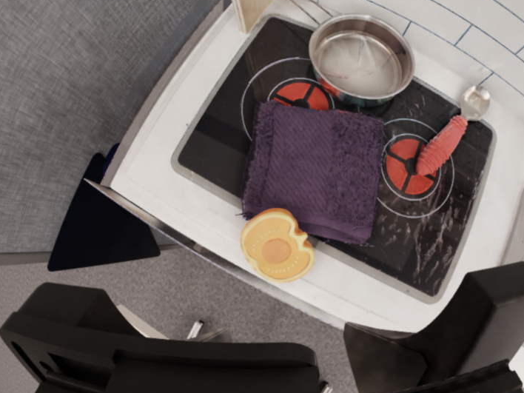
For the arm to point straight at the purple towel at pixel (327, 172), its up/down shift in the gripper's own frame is 2.0 in up.
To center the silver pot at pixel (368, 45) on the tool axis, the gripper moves 3.4 in to the right and 6.3 in up.
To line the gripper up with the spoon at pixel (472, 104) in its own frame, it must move 4.5 in up.
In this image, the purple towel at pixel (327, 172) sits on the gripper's right.
